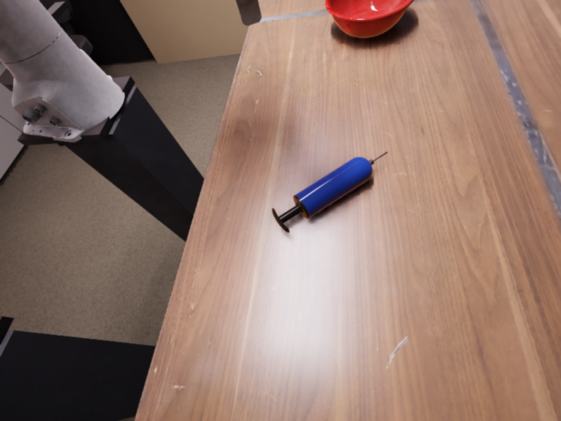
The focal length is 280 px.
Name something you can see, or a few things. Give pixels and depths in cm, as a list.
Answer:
- blue air pump [306,206]: 35.5 cm

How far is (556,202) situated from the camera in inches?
13.05

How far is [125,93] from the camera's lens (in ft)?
1.975

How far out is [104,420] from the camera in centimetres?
53.6

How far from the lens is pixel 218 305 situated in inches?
13.72

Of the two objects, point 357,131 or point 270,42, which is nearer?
point 357,131

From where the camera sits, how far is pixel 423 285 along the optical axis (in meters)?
0.315

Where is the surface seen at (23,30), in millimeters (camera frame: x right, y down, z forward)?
(-386, -271, 423)

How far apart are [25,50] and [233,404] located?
588 millimetres

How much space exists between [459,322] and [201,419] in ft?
0.942

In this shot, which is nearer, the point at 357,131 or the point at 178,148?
the point at 357,131

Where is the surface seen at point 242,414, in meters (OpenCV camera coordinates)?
(-0.040, 0.210, 0.290)

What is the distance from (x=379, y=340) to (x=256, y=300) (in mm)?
144

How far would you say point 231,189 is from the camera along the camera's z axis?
432mm

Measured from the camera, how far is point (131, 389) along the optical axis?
0.606m

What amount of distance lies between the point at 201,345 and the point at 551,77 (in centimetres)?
61.8

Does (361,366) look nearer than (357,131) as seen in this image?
Yes

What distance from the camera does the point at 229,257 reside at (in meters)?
0.377
